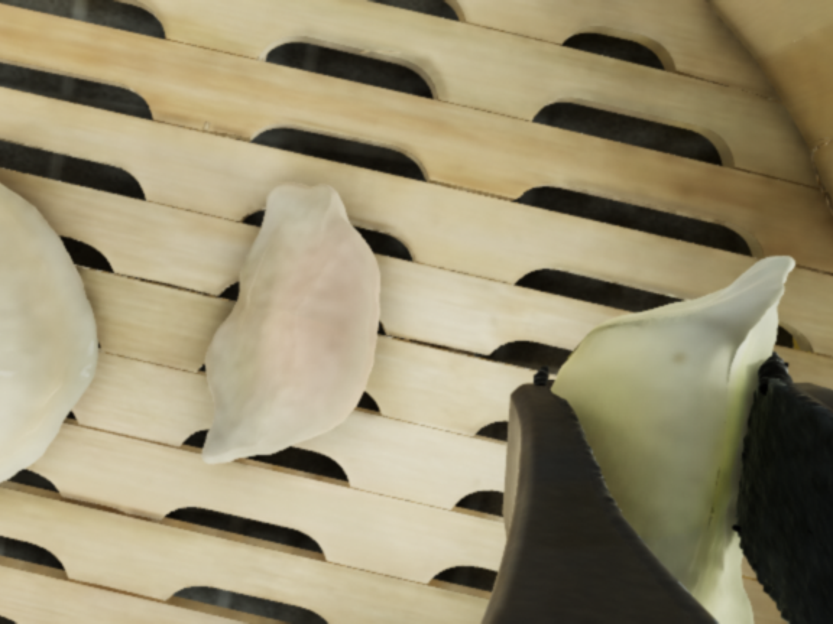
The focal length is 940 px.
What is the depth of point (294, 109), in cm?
16.4
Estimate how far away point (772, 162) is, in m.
0.163
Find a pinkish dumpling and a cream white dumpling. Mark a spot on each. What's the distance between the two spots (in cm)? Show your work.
Pinkish dumpling: at (324, 327), depth ~ 14.5 cm
Cream white dumpling: at (19, 379), depth ~ 14.7 cm
Difference across the image ~ 4.8 cm
Depth difference = 14.7 - 14.5 = 0.2 cm
Distance = sqrt(difference across the image**2 + depth difference**2) = sqrt(4.8**2 + 0.2**2) = 4.8 cm
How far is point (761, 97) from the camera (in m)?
0.163
